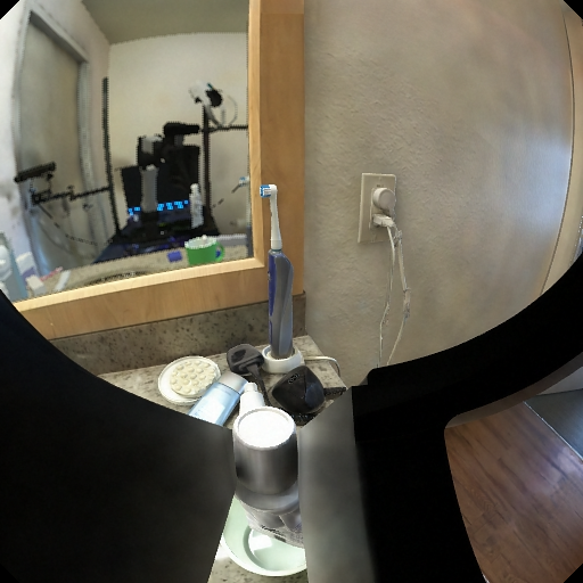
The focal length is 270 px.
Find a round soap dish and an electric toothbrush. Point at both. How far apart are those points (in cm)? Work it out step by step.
Round soap dish: pixel (164, 375), depth ≈ 35.4 cm
Electric toothbrush: pixel (280, 329), depth ≈ 35.2 cm
Gap in the image plane ≈ 18.3 cm
Depth gap = 35.4 − 35.2 = 0.2 cm
Total distance = √(gap in the image plane² + depth gap²) = √(18.3² + 0.2²) = 18.3 cm
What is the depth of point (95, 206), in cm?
26.9
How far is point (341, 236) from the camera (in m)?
0.420
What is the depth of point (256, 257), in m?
0.375
